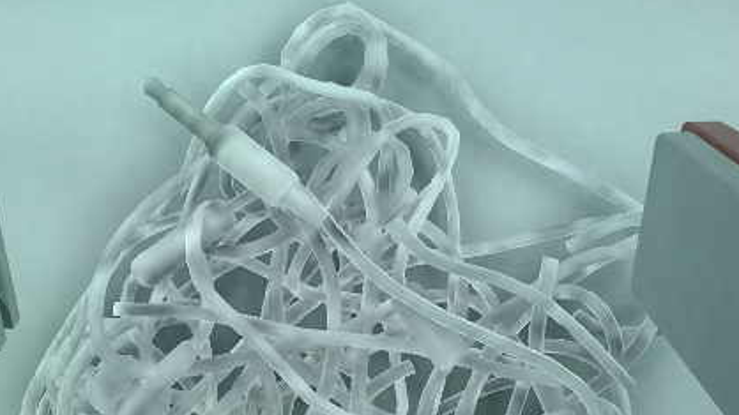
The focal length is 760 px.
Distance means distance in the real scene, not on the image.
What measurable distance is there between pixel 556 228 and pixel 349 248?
0.053m

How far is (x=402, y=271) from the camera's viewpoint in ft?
0.393

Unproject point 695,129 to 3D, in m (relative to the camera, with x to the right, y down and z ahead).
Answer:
(0.031, -0.007, 0.074)

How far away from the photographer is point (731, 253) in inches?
2.46

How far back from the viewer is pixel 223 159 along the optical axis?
0.344 ft

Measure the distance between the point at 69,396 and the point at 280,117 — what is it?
0.059m

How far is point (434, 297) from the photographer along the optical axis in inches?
5.57

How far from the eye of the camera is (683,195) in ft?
0.230

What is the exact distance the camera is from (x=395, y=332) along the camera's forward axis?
126 millimetres

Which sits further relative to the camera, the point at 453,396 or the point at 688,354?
the point at 453,396

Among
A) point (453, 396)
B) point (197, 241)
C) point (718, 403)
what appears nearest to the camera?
point (718, 403)

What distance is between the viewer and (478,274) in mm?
114

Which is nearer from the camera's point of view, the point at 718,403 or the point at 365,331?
the point at 718,403

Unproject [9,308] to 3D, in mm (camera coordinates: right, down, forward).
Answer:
(-36, 10, 75)

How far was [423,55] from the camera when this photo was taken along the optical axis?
14.2 centimetres

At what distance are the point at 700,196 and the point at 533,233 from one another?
79 mm

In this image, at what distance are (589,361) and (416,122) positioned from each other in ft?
0.168

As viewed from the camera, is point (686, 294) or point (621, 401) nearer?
point (686, 294)

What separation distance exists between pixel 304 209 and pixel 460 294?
4.0cm

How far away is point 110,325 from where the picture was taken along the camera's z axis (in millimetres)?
126

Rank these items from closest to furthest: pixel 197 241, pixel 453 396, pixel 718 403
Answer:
pixel 718 403
pixel 197 241
pixel 453 396

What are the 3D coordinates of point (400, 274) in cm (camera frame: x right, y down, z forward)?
(0.5, 1.1, 11.9)
